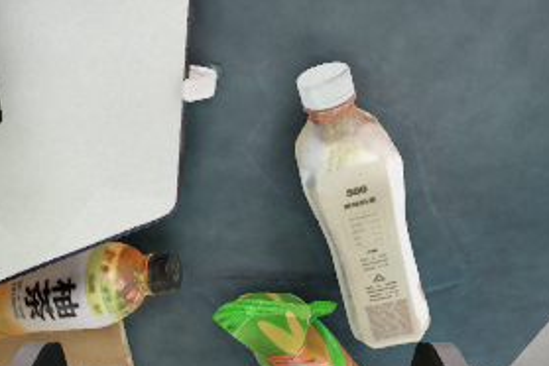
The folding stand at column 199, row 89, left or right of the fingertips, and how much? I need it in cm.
2.4 cm to the left
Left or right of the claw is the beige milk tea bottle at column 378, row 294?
right
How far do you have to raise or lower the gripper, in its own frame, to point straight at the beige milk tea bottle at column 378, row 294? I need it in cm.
10.8 cm down
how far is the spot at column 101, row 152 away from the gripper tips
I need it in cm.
13.4 cm
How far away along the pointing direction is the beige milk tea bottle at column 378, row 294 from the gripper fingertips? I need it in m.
0.124 m
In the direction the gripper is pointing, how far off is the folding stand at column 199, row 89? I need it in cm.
13.5 cm
